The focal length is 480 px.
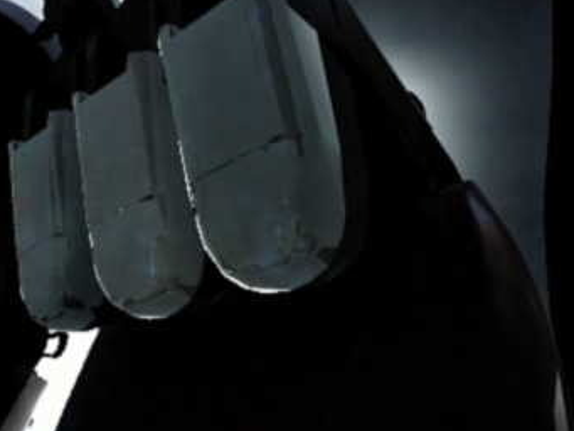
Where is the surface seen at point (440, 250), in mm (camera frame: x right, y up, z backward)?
(21, -5, -70)

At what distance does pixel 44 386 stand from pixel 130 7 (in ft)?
0.608

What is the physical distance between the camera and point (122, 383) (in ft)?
0.287

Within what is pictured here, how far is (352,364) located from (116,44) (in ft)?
0.193

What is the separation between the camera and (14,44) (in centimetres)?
15.0

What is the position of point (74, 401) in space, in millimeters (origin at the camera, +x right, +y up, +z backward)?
(-43, -37, -94)

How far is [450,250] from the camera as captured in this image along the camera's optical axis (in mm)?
70

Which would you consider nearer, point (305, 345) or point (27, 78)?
point (305, 345)

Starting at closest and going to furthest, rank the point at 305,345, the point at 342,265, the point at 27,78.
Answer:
1. the point at 342,265
2. the point at 305,345
3. the point at 27,78

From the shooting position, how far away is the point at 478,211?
0.244ft

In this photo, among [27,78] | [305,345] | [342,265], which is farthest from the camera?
[27,78]

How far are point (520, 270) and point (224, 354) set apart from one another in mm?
47

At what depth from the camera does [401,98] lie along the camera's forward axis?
3.25 inches

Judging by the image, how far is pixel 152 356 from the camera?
88 mm

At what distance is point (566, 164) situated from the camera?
782mm

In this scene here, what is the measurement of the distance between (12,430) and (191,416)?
157 millimetres

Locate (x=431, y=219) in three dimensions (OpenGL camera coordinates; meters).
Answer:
(0.021, -0.001, -0.074)

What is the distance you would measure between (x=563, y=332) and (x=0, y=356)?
3.037 feet

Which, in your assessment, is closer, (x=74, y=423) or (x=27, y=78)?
(x=74, y=423)

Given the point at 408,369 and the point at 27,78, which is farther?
the point at 27,78

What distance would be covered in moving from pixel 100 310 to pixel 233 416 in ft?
0.080

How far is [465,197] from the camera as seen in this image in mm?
76

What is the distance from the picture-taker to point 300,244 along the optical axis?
1.65 inches
